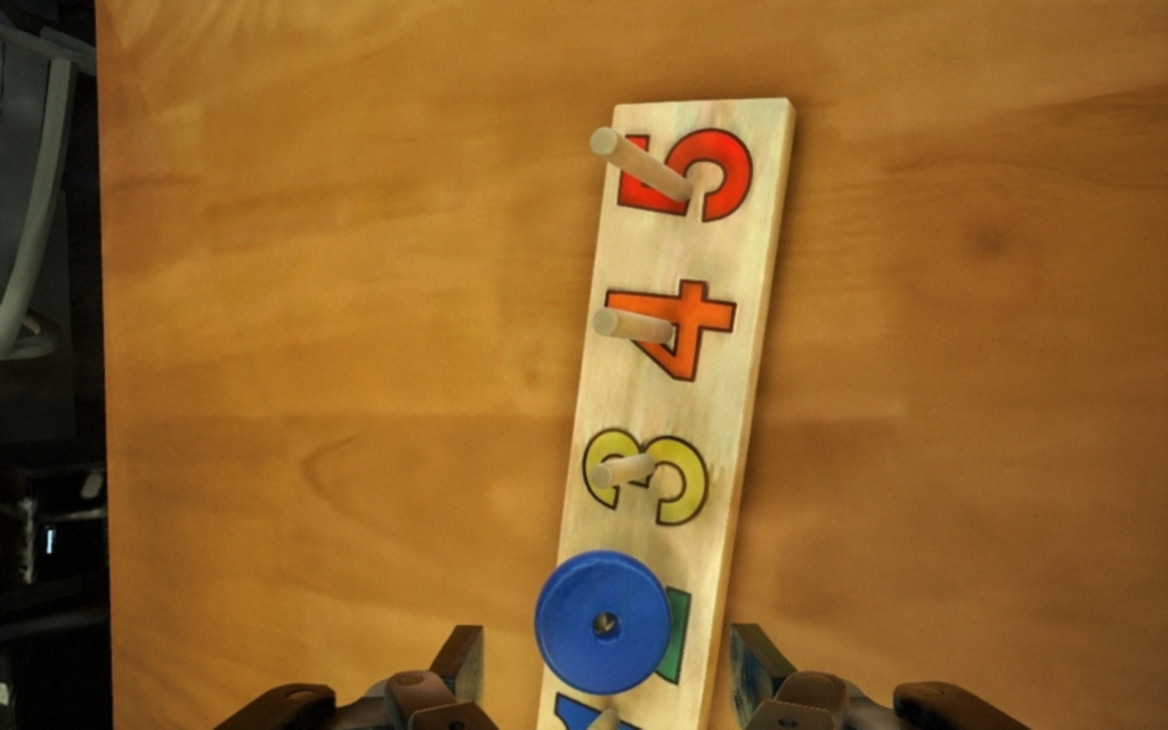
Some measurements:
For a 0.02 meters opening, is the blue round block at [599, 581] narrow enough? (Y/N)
N
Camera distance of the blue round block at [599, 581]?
Its depth is about 0.191 meters.
